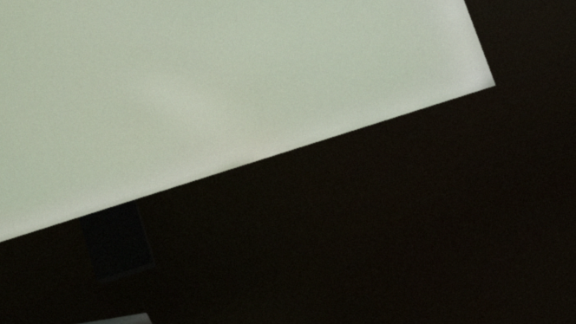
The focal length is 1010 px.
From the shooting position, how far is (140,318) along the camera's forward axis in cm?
34.4

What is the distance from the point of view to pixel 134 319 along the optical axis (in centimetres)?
34.4

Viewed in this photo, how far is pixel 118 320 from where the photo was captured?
34.3 cm

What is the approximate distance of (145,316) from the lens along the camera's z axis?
1.129 ft
